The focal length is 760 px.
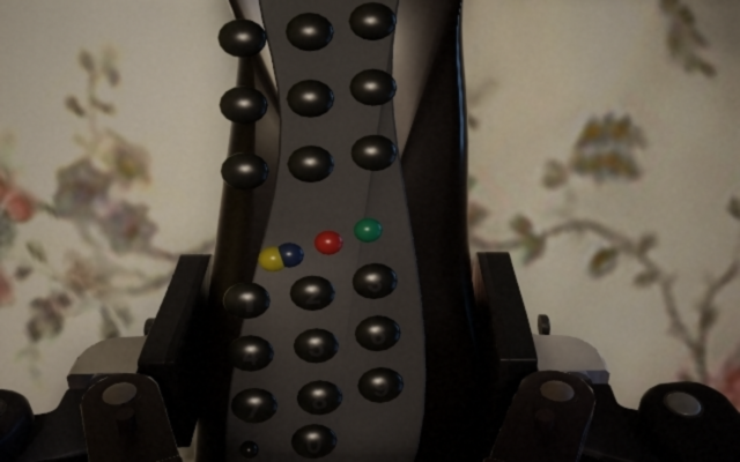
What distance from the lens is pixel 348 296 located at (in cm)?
14.3

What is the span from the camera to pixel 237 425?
5.63 inches

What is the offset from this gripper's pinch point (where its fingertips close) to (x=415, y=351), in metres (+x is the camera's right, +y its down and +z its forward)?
(0.014, 0.013, -0.023)

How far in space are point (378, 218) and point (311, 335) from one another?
0.083 ft

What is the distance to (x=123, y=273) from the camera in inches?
7.47

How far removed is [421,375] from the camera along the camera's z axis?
14.5 centimetres

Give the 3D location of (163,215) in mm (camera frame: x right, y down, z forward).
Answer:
(-52, -4, 190)

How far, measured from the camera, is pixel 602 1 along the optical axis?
199 millimetres

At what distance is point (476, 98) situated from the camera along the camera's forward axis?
0.639ft

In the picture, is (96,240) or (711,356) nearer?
(96,240)

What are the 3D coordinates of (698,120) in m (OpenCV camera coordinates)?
(0.089, -0.030, 0.203)

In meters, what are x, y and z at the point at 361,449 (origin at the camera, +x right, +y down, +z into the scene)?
(-0.002, 0.042, 0.145)

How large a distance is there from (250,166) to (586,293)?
0.106 meters

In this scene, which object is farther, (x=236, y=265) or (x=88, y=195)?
(x=88, y=195)

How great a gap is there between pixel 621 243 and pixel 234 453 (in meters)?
0.117

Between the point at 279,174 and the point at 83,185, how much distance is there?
0.237ft

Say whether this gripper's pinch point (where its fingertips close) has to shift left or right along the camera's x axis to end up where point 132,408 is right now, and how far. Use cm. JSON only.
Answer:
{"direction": "left", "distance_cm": 3.2}

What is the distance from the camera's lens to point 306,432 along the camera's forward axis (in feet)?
0.469

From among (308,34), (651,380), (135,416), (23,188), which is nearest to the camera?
(135,416)

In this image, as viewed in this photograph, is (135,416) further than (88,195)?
No

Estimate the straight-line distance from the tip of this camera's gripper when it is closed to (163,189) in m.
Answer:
0.055

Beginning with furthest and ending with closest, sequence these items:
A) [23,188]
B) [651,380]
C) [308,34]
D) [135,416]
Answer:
[651,380]
[23,188]
[308,34]
[135,416]

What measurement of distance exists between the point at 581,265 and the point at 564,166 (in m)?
0.027

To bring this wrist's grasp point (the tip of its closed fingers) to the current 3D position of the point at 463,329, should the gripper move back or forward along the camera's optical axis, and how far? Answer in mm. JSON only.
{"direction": "back", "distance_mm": 22}

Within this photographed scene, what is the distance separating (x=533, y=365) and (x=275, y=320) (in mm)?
48

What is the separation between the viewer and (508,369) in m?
0.129

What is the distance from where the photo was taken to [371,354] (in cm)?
14.4
